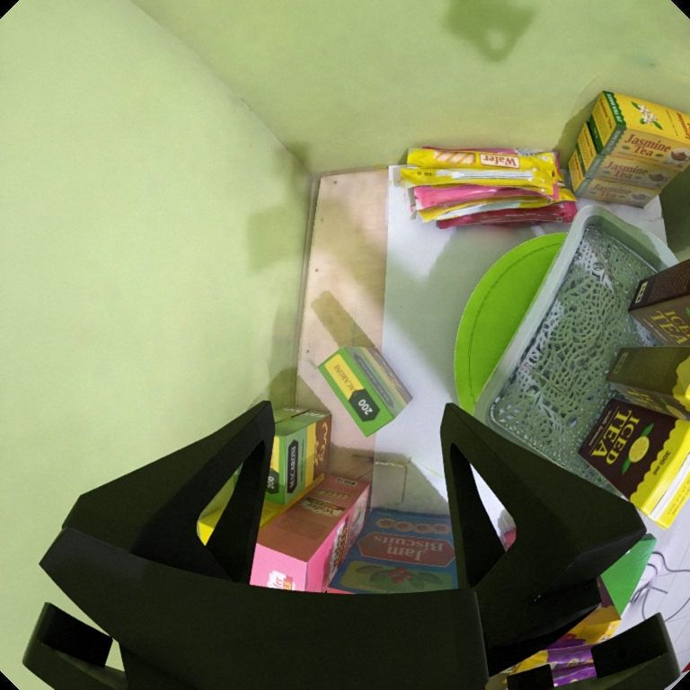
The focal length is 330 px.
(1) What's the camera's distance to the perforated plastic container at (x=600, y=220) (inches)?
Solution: 8.9 in.
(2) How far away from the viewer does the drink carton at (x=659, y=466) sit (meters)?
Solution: 0.122 m.
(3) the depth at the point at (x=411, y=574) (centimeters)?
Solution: 29.3 cm.
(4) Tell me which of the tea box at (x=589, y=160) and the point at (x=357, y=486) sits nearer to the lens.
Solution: The tea box at (x=589, y=160).
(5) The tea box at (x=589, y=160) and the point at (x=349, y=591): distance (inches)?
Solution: 22.4 in.
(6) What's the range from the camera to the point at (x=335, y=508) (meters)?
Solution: 0.373 m.
